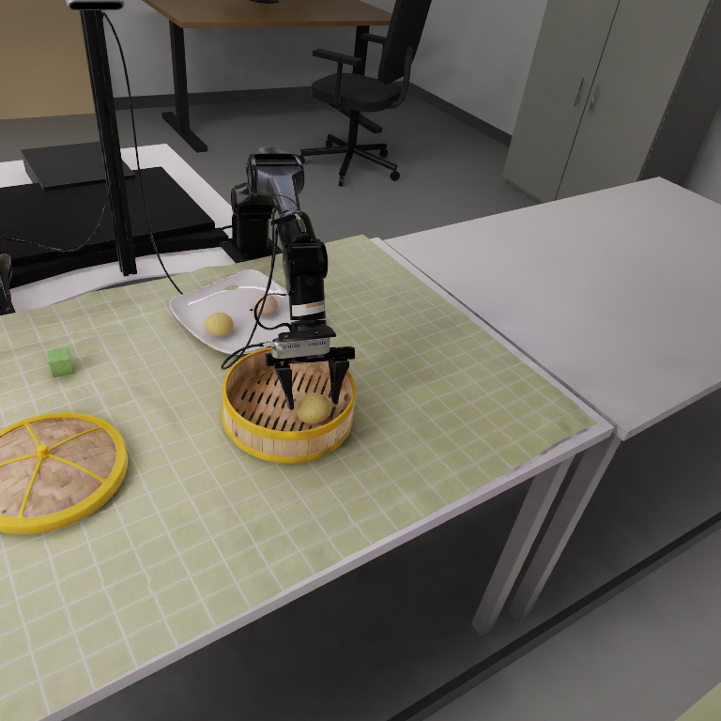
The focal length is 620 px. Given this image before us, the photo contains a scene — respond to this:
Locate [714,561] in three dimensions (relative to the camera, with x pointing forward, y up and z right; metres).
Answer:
(1.841, -0.597, 1.050)

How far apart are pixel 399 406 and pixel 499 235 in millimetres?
778

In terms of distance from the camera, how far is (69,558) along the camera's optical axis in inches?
32.01

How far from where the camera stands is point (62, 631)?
73.9 centimetres

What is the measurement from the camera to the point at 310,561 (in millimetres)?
843

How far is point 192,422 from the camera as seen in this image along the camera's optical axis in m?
1.024

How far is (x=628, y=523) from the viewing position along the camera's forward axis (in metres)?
1.919

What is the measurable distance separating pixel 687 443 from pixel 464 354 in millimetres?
1412

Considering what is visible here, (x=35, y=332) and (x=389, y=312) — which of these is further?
(x=389, y=312)

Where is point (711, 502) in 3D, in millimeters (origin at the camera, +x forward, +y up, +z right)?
(2022, -463, 1141)

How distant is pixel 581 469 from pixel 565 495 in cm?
9.0

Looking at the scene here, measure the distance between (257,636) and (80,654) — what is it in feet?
2.855

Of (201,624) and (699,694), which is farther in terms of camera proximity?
(699,694)

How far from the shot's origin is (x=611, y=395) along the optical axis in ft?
3.931

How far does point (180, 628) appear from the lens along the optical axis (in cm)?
75.7

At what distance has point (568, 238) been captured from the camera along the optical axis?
5.618 feet
